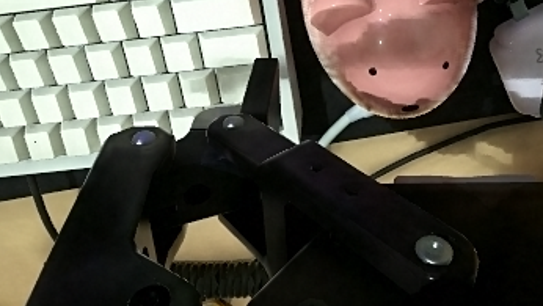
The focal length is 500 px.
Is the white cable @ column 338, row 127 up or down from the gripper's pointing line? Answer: down
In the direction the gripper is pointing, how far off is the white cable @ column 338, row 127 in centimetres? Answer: 9.6
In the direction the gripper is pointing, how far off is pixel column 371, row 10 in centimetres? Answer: 0.8
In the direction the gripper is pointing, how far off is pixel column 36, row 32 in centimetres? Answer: 7.0
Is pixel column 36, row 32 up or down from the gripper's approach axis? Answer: down
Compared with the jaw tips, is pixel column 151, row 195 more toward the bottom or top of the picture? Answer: bottom
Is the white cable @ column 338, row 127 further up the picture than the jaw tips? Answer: no
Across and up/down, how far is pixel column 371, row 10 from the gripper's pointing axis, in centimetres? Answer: left by 1.2 / up by 1.8
